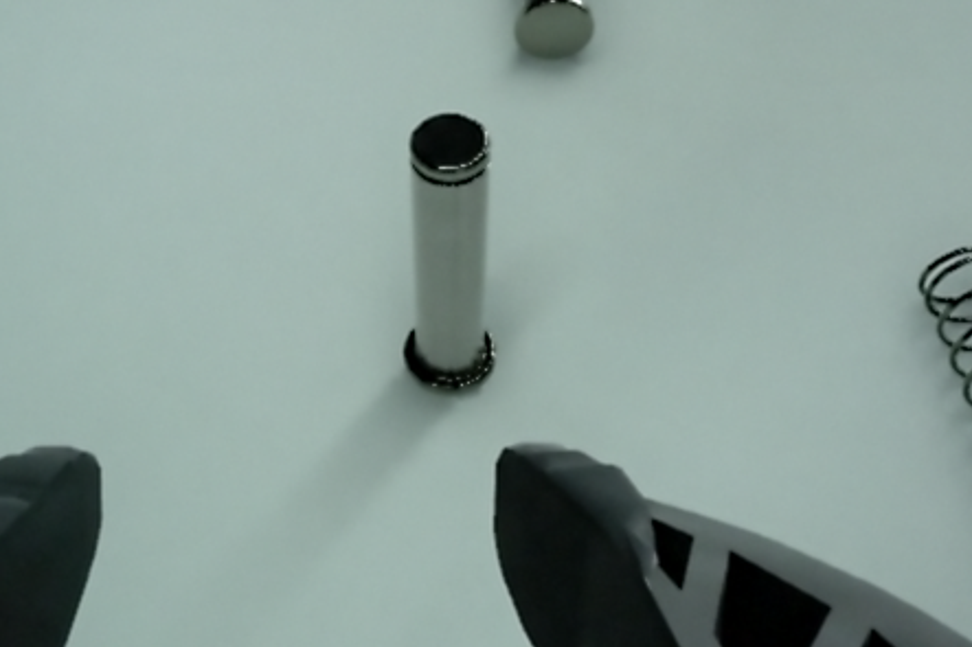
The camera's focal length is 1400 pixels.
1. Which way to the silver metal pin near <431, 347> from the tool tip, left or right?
I'd say right.
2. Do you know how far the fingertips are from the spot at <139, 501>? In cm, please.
About 11.8cm from the spot at <139, 501>.
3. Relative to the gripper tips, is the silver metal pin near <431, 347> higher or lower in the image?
In the image, the silver metal pin near <431, 347> appears higher than the gripper tips.
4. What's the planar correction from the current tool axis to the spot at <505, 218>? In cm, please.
Shift 3.6cm right and 1.6cm down.
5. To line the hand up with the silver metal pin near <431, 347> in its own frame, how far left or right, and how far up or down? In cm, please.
It's 2.0cm right and 2.8cm down.
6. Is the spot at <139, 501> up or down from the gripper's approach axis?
Move down.
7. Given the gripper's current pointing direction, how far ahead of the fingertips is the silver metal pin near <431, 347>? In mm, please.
I'd say 111mm.
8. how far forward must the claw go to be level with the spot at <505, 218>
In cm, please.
Roughly 14.6cm.
